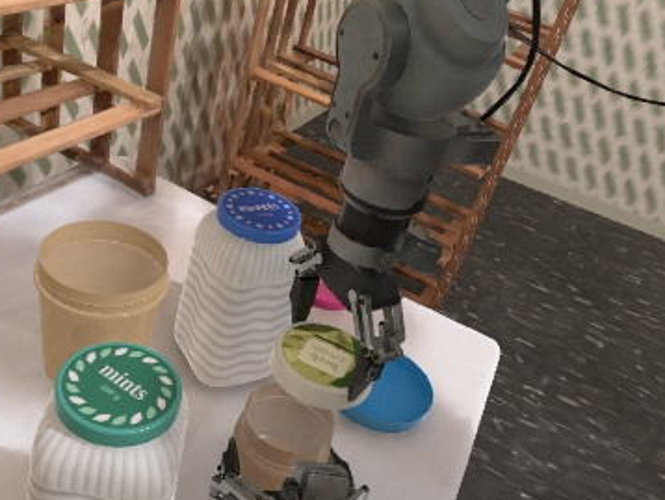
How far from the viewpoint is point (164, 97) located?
997mm

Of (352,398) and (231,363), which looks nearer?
(352,398)

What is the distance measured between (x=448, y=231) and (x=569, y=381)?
19.14 inches

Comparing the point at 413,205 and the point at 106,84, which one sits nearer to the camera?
the point at 413,205

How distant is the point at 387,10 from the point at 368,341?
24.7 centimetres

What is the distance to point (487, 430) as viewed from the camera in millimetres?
1534

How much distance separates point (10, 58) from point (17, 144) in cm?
35.7

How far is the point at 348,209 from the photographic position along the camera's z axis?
21.55 inches

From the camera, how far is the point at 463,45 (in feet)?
1.433

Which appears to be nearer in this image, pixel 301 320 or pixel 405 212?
pixel 405 212

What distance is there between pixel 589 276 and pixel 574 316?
0.268m

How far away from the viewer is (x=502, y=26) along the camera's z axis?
17.72 inches

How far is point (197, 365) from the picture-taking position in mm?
772

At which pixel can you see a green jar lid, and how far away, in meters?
(119, 376), 0.486 meters

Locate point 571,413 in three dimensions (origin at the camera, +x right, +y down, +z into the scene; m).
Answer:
(0.536, 0.371, 1.658)

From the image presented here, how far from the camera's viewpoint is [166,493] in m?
0.481

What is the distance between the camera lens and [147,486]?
0.467 m

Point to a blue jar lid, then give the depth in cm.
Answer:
(275, 212), 72.8 cm

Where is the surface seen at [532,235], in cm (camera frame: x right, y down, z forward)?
(63.7, -4.7, 235.4)
